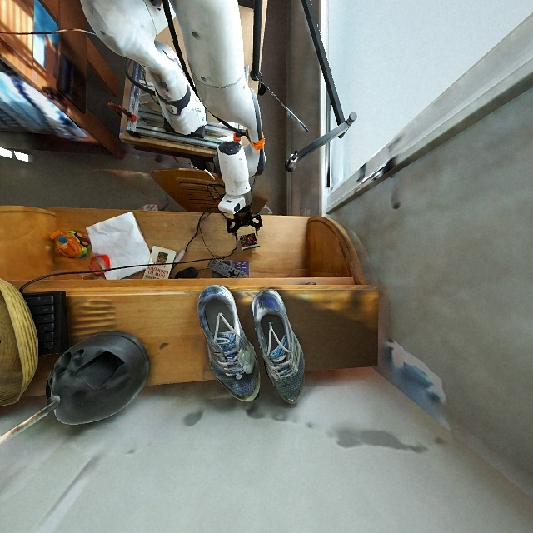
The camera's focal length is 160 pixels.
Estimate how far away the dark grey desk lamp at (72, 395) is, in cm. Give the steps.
Actual size: about 12.6 cm
Opposite edges: (54, 365), (88, 422)
Size in the image = sqrt((88 - 54)^2 + (422 - 365)^2) = 66 px
Distance from the camera = focal length * actual size / size in the image = 160 * 12.6 / 66 = 30.5 cm
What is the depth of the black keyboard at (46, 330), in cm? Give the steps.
Actual size: about 13.1 cm
Opposite edges: (43, 292), (48, 354)
Size in the image = sqrt((48 - 43)^2 + (354 - 292)^2) = 62 px
Distance from the camera = focal length * actual size / size in the image = 160 * 13.1 / 62 = 33.8 cm
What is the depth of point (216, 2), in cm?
23.9
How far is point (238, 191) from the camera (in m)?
0.539
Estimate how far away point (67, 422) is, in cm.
29.8
